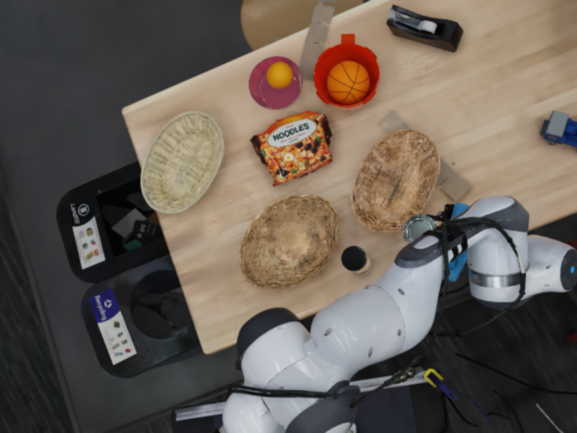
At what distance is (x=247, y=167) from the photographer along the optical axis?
1.79m

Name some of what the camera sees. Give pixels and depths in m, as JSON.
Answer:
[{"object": "orange packet", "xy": [280, 149], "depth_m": 1.737}, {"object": "brown basket", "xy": [426, 186], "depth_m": 1.697}, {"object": "flat strip", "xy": [449, 186], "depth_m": 1.699}, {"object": "pale yellow basket", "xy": [177, 204], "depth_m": 1.782}]

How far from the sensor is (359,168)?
1.68 m

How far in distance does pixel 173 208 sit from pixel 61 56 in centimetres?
150.9

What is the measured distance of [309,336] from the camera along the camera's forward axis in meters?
1.19

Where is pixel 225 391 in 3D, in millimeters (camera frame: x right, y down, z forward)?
(-213, 587, 2741)

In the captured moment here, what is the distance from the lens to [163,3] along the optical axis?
2991 mm

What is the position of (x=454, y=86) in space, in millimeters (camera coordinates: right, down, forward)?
(354, -276, 1735)

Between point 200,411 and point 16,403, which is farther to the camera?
point 16,403

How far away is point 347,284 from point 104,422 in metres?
1.44

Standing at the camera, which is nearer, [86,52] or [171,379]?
[171,379]

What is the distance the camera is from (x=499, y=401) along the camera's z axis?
2584 millimetres

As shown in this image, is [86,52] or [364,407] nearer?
[364,407]

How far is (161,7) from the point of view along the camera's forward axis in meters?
2.99

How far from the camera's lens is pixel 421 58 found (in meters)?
1.76

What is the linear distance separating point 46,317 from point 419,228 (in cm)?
175.8

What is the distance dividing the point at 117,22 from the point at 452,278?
202.0 centimetres

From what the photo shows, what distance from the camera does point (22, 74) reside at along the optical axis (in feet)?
10.01
